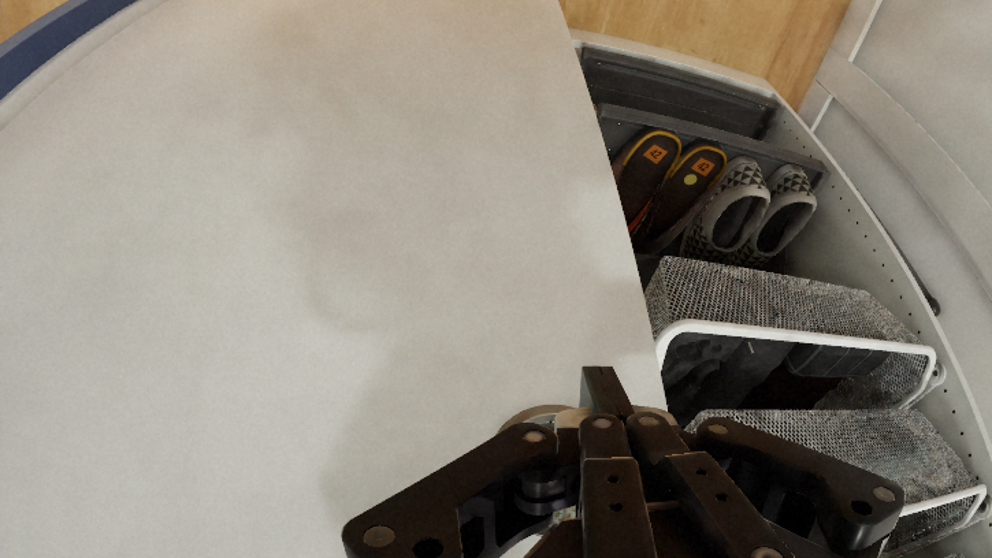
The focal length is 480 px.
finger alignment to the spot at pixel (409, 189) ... left 9 cm, then up 7 cm
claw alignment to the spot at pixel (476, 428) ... left 4 cm, then down 3 cm
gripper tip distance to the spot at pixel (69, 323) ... 29 cm
